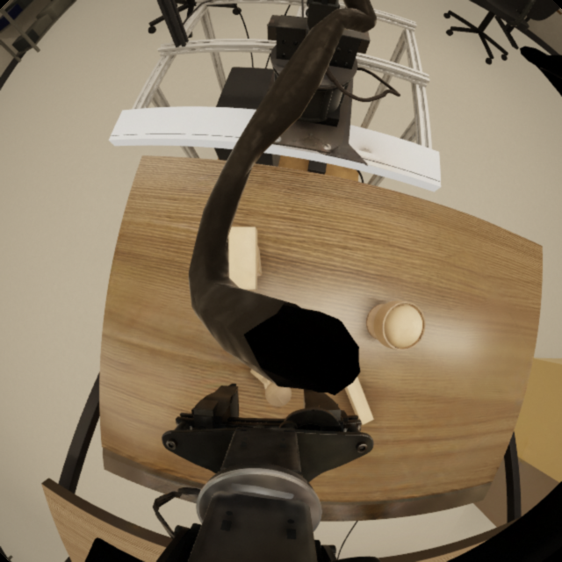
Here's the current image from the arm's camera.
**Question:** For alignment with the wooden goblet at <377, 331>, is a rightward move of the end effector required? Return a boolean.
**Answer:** true

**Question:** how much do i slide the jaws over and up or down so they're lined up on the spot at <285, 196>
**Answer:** right 13 mm; up 190 mm

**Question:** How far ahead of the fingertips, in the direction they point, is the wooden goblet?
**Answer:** about 68 mm

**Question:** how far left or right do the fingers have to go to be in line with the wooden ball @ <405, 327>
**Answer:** right 117 mm

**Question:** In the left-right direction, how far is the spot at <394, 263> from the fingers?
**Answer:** right 139 mm

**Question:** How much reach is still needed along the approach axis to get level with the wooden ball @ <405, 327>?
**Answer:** about 42 mm

